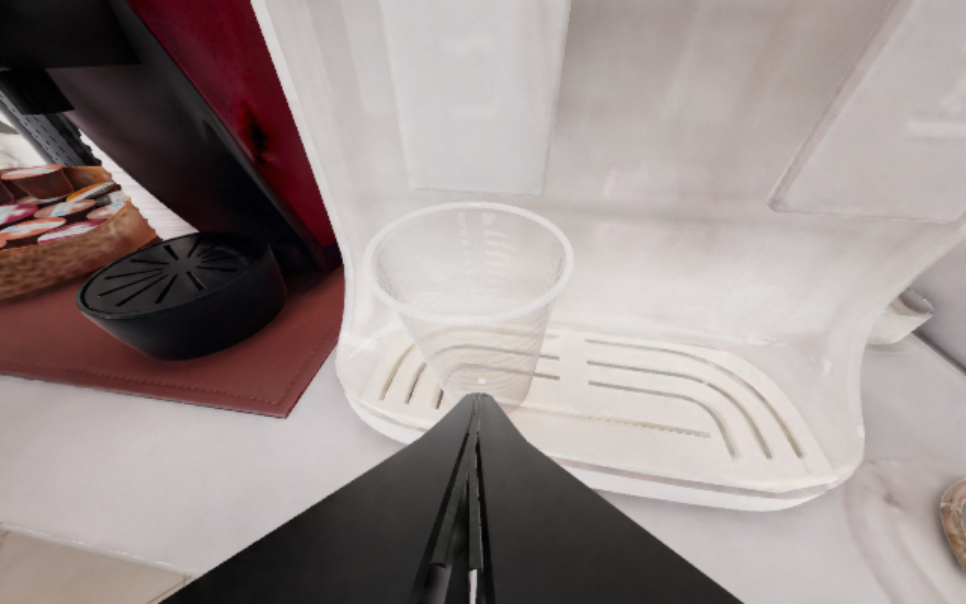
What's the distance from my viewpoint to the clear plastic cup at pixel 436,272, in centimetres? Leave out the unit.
13.8
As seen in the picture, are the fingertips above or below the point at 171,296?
below
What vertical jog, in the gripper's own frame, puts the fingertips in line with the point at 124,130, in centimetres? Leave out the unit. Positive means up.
+10.4
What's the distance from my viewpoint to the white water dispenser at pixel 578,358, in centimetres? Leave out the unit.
16.6
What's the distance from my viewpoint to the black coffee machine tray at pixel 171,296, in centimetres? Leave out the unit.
18.4
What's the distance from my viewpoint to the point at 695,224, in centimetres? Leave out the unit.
15.2
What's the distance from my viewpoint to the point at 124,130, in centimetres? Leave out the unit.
18.9
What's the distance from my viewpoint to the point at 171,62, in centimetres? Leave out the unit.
14.8
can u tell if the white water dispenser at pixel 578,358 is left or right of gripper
right
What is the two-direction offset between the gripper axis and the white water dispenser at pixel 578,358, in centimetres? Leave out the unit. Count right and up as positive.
+5.5, -2.4
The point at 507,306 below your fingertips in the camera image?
no
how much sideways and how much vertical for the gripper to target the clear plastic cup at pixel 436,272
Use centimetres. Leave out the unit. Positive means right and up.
-1.9, +2.7
